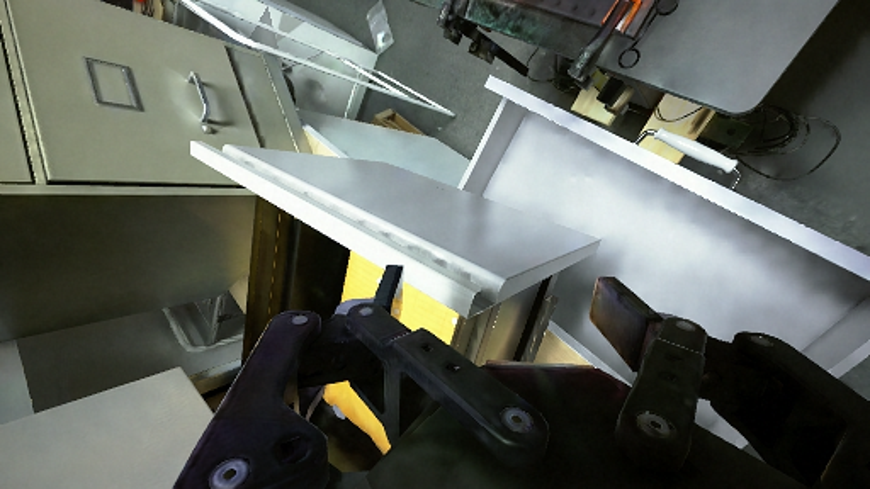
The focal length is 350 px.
Tell me the sideways distance I'd have to cover to line up with the surface at x=639, y=61. [m] 0.223 m to the right
Report the depth value at the surface at x=379, y=245. [m] 0.226 m
Is 0.2 m more than the distance from the fingertips to the surface at x=773, y=224? no
What's the horizontal offset of the surface at x=379, y=245 from the tool tip in this view? [m] 0.063 m to the left
